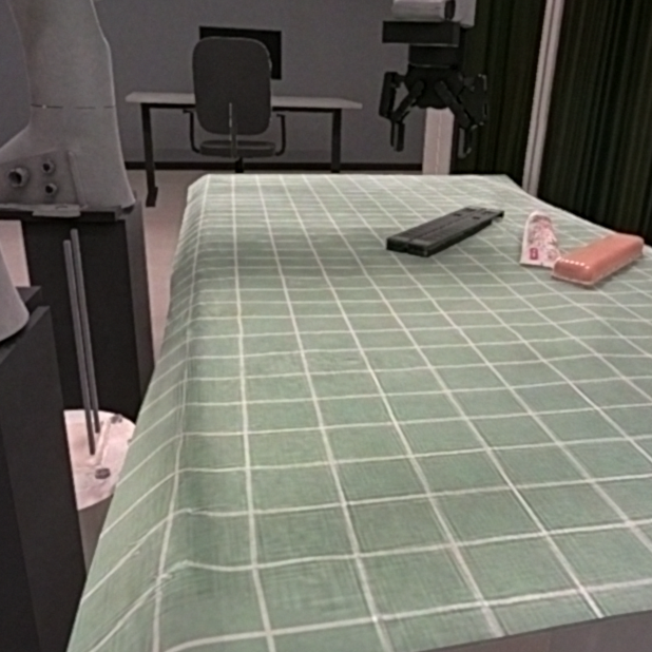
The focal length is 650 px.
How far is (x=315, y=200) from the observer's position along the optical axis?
1.10 metres

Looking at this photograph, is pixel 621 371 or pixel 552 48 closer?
pixel 621 371

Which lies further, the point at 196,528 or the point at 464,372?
the point at 464,372

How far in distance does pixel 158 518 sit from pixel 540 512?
199 millimetres

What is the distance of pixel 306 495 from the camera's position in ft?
1.15

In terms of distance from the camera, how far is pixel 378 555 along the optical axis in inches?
12.13

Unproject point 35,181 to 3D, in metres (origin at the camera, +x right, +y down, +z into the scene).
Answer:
(-0.399, -0.200, 0.924)

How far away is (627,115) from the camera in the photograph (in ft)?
3.29

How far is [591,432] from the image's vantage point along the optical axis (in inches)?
16.20

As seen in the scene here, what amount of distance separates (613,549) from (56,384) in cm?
50.7

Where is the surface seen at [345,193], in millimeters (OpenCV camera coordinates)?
(37, -240, 1168)

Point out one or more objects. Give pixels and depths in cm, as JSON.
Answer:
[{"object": "white toothpaste tube", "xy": [542, 246], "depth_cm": 79.1}, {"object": "pink long case", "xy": [612, 252], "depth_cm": 74.3}, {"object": "black folded laptop stand", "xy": [454, 232], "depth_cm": 84.7}]

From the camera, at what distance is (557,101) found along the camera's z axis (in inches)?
49.84

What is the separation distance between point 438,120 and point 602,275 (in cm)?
113.2

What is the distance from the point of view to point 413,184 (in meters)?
1.29

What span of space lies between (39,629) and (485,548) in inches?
17.42

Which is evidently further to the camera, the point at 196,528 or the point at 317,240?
the point at 317,240

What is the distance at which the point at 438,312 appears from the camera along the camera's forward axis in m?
0.61
